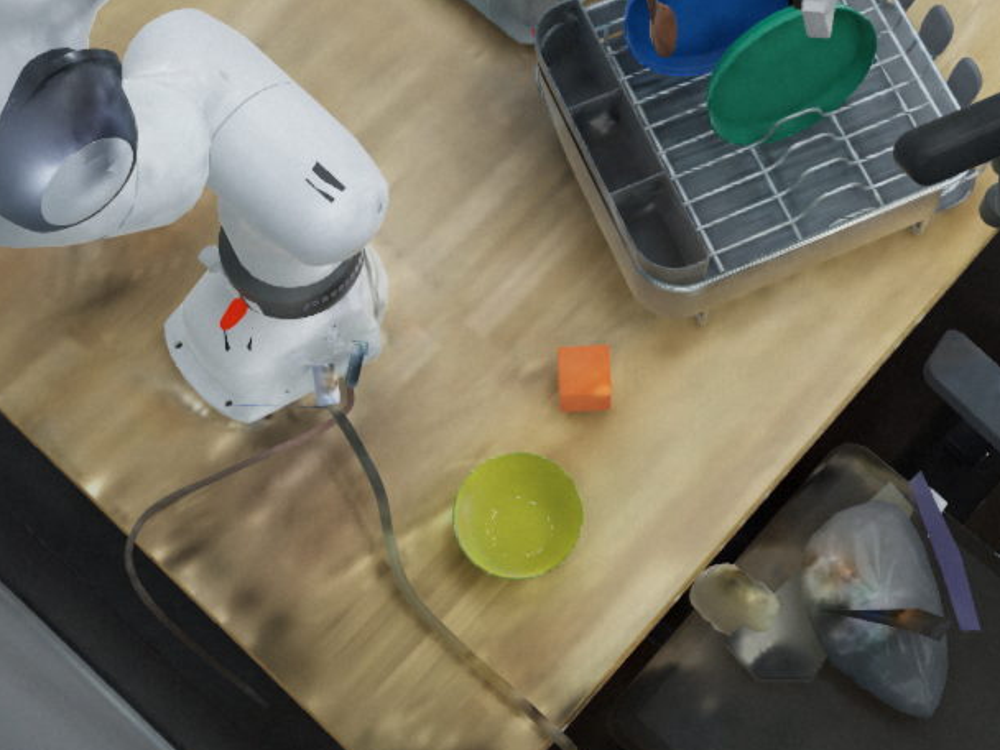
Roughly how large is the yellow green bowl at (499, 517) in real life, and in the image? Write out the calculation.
Physical span ≈ 12.1 cm
Edge pixels: (452, 516), (583, 516)
Span in the image = 583 − 452 = 131 px
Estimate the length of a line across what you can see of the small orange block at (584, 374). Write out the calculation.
Physical span ≈ 6.6 cm
Edge pixels: (583, 345), (586, 411)
Span in the image = √((586 − 583)² + (411 − 345)²) = 66 px
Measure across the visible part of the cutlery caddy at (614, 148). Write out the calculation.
Physical span ≈ 6.4 cm
Edge pixels: (587, 162), (647, 132)
Span in the image = √((647 − 587)² + (162 − 132)²) = 67 px
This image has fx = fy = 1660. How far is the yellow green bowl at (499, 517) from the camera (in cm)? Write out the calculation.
Depth = focal length × physical span / span in the image = 1660 × 12.1 / 131 = 153.3 cm
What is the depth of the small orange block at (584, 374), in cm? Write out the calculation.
Depth = focal length × physical span / span in the image = 1660 × 6.6 / 66 = 166.0 cm
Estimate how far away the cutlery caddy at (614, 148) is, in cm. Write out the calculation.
Depth = focal length × physical span / span in the image = 1660 × 6.4 / 67 = 158.6 cm
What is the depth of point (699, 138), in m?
1.677
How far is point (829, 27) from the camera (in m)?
1.360
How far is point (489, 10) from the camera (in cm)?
174.5
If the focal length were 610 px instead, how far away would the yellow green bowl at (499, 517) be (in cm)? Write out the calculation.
Depth = focal length × physical span / span in the image = 610 × 12.1 / 131 = 56.3 cm
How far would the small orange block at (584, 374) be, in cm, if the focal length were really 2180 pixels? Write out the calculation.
Depth = focal length × physical span / span in the image = 2180 × 6.6 / 66 = 218.0 cm
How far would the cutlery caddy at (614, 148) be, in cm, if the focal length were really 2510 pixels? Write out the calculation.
Depth = focal length × physical span / span in the image = 2510 × 6.4 / 67 = 239.8 cm
